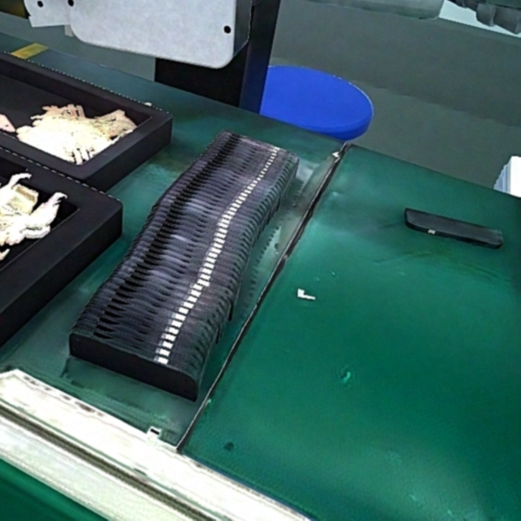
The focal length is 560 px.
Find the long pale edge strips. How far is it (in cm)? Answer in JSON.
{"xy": [161, 487], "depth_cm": 26.4}
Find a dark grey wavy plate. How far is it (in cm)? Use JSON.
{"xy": [147, 267], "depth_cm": 34.2}
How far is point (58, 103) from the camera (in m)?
0.51
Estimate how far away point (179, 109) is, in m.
0.55
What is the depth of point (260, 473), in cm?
27.0
